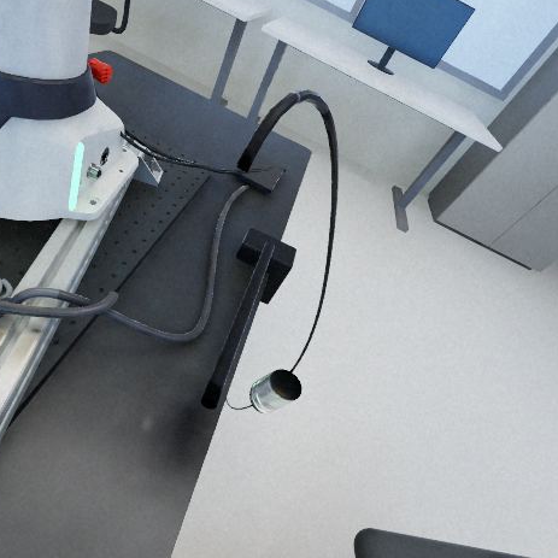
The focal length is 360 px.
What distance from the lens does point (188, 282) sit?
0.46 meters

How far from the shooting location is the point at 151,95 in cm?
78.9

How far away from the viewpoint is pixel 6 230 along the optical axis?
0.37 m

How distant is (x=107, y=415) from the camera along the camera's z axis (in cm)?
31.1

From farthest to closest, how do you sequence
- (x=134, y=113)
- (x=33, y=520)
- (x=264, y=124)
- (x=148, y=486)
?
(x=134, y=113) → (x=148, y=486) → (x=33, y=520) → (x=264, y=124)

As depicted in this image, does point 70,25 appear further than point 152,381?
No

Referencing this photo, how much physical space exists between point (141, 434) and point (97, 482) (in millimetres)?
49

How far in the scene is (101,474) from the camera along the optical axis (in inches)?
11.10

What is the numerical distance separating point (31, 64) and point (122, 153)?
8.29 inches

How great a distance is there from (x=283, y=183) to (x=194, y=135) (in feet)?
0.71

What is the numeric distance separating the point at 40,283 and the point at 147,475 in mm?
195

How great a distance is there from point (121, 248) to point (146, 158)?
0.20m

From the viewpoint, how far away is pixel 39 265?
31.4 cm

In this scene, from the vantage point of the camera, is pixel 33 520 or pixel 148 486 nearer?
pixel 33 520

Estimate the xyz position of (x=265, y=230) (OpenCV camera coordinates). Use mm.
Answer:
(-30, -84, 614)

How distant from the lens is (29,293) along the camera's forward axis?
0.27 meters

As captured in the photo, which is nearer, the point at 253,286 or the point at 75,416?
the point at 75,416

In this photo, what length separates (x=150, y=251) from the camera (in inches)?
18.10

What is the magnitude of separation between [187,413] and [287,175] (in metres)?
0.58

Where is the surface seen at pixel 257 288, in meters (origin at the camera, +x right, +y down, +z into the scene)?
(-0.032, 0.010, 0.449)

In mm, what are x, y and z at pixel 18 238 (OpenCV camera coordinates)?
(-295, -46, 370)

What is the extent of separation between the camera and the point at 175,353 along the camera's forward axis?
0.38 metres

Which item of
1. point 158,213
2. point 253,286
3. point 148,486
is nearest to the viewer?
point 148,486
